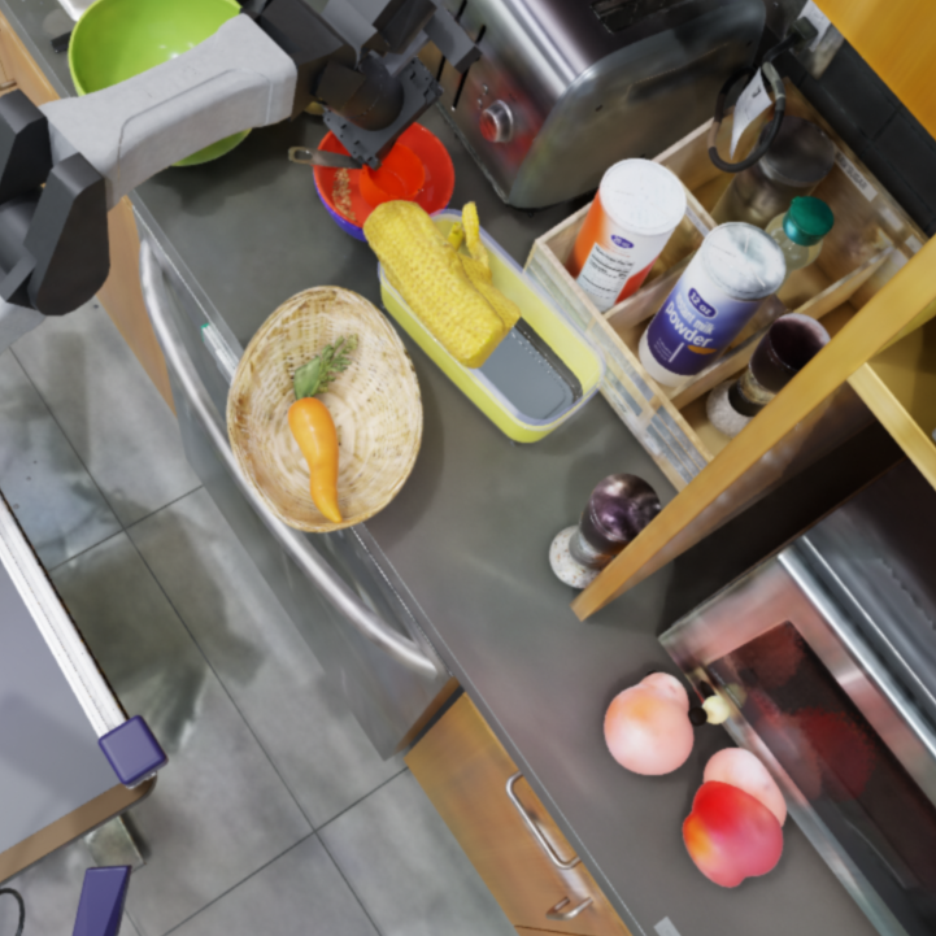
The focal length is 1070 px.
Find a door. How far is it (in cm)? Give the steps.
Position in the image: (531, 889)
Endpoints: (432, 727), (572, 933)
Apparent size = sqrt((572 - 432)^2 + (933 - 727)^2) = 249 px
Physical size: about 29.7 cm
Distance = focal length * physical size / apparent size = 1070 * 29.7 / 249 = 127.6 cm
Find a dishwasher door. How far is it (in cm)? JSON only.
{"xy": [405, 679], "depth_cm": 118.9}
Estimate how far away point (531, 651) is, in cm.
98.5
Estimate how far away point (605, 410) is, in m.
1.08
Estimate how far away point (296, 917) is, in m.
1.68
